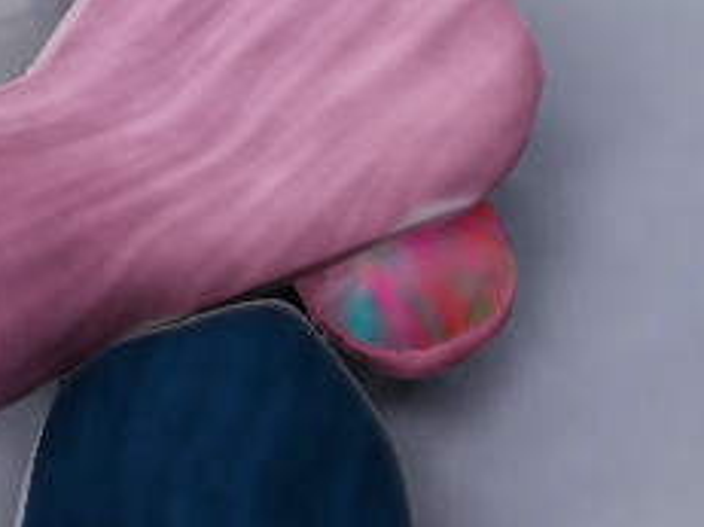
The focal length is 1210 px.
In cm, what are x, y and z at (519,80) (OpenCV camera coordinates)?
(3.0, -3.3, 22.7)

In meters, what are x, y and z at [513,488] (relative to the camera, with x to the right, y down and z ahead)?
(0.029, 0.041, 0.223)

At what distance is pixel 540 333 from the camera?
0.24 m

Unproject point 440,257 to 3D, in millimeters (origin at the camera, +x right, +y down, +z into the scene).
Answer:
(16, -1, 224)

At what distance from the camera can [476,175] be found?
0.22 meters

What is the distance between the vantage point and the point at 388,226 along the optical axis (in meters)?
0.22

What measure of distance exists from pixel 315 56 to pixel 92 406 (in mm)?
78

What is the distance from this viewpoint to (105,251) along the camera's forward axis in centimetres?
20.9

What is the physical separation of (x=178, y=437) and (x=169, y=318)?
0.098ft

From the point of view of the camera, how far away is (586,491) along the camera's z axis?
0.22m

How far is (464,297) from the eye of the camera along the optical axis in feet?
0.72

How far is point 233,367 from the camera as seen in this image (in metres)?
0.21

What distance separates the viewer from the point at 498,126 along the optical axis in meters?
0.22

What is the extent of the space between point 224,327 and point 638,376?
0.265 ft

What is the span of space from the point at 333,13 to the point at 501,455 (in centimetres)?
8.8

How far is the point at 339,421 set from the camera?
0.20 m
